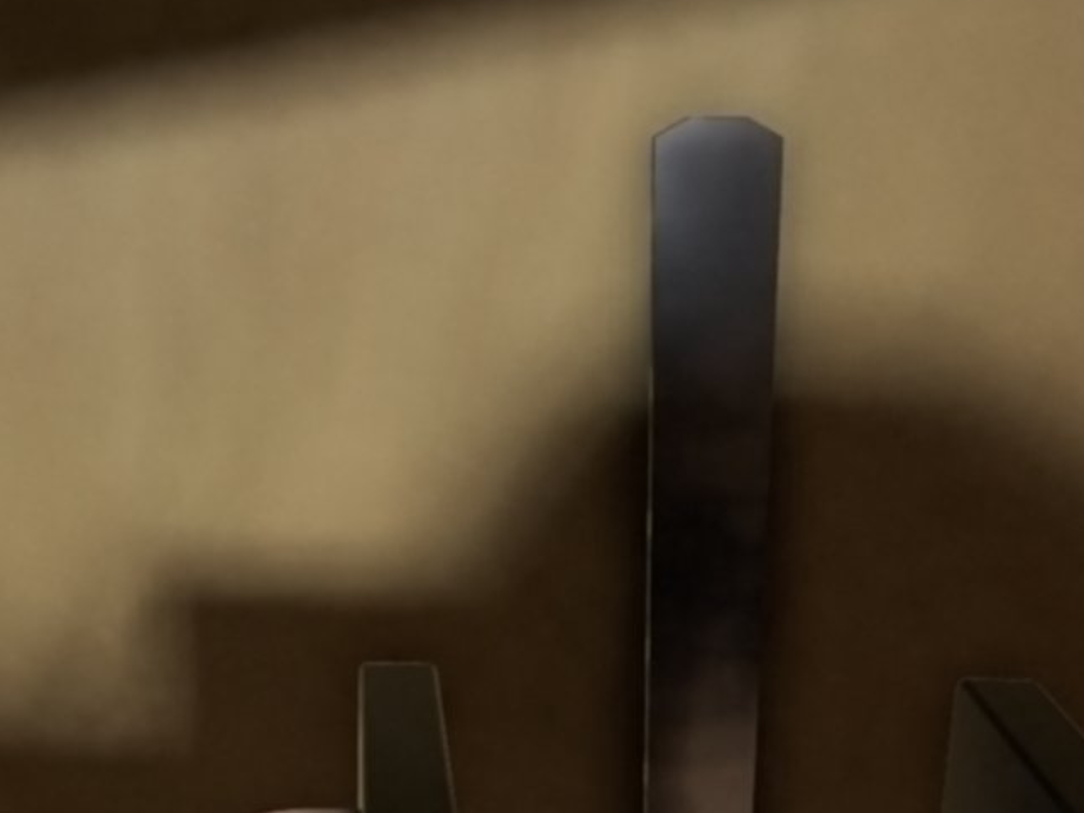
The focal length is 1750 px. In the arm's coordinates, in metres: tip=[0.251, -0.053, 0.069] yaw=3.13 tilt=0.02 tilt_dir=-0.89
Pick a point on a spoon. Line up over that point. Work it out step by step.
Spoon: at (724, 470)
Where the gripper would land: (661, 699)
Error right in the picture ≈ 0.006 m
Error up in the picture ≈ 0.024 m
Picture right, in the arm's axes = (cos(yaw), sin(yaw)) = (cos(3.13), sin(3.13)) = (-1.000, 0.012)
Picture up, in the arm's axes = (-sin(yaw), cos(yaw)) = (-0.012, -1.000)
Move = error right × picture right + error up × picture up = 0.006 × (-1.000, 0.012) + 0.024 × (-0.012, -1.000) = (-0.006, -0.024) m
Goal = tip + move = (0.251, -0.053) + (-0.006, -0.024) = (0.245, -0.077) m
Distance to move = √((-0.006)² + (-0.024)²) = 0.025 m
Lined up to begin with (within 0.02 m)? 0.025 ≥ 0.02, so no
